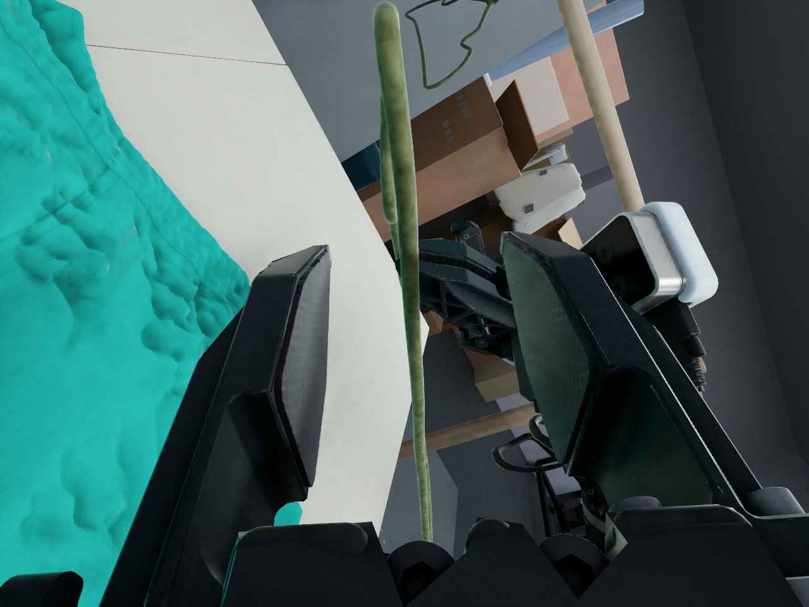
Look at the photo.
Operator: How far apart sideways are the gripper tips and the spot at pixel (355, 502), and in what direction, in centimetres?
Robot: 3.8cm left, roughly.
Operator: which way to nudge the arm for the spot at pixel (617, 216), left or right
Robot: The answer is right.
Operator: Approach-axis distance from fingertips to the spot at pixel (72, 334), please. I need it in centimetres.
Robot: 6.1cm.
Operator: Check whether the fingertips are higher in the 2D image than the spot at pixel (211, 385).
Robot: Yes.
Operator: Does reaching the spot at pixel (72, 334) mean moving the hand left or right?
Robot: Should be left.
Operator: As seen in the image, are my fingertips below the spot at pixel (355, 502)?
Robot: No.
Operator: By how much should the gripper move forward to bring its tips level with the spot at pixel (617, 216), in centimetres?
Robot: Roughly 9.1cm ahead of the tips.
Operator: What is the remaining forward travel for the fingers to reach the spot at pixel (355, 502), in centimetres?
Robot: I'd say 8.2cm.
